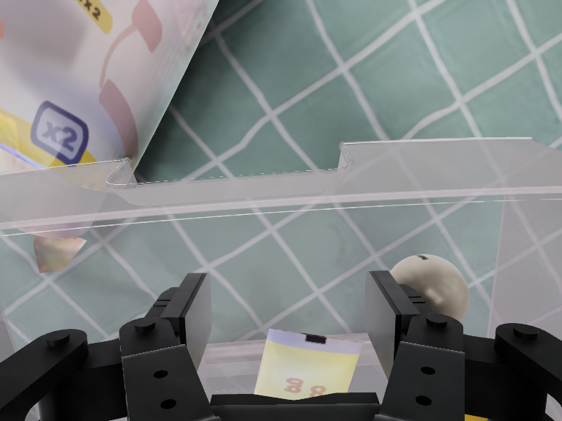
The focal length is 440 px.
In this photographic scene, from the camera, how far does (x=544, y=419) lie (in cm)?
10.0

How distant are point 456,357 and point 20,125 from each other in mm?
168

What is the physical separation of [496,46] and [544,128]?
0.051 meters

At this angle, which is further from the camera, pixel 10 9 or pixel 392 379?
pixel 10 9

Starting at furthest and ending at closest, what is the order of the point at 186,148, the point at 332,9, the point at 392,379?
the point at 186,148, the point at 332,9, the point at 392,379

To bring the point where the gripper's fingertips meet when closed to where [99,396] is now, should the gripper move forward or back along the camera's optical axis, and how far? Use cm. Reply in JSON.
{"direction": "back", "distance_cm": 4.9}

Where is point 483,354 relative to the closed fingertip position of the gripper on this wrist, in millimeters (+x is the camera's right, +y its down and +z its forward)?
(44, 2, -47)

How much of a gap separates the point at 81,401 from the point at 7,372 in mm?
18

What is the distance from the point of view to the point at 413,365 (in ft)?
0.259

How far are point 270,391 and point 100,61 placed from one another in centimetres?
14.2

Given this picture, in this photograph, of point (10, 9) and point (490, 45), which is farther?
point (490, 45)

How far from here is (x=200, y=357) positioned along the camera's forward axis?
132mm

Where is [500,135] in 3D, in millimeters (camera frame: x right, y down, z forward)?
(112, -38, 223)

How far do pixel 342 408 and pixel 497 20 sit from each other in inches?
7.83

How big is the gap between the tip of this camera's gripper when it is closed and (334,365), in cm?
4.2

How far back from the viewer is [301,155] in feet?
0.733

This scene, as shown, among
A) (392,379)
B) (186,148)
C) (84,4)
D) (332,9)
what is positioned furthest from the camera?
(186,148)

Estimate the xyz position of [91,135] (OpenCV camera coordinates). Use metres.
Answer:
(-0.073, -0.029, 0.169)

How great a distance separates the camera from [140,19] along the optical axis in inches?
6.09

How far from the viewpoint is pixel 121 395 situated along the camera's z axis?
3.96 inches

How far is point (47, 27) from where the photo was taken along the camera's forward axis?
6.07 inches

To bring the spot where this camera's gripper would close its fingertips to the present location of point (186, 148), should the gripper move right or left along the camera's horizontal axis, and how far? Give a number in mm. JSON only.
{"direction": "left", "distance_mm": 50}

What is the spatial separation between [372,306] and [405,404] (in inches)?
2.83

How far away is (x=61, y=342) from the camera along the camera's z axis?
0.097 meters

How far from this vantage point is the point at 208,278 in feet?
0.480

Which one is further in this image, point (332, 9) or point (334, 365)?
point (332, 9)

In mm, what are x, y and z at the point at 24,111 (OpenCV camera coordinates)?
(-97, -37, 164)
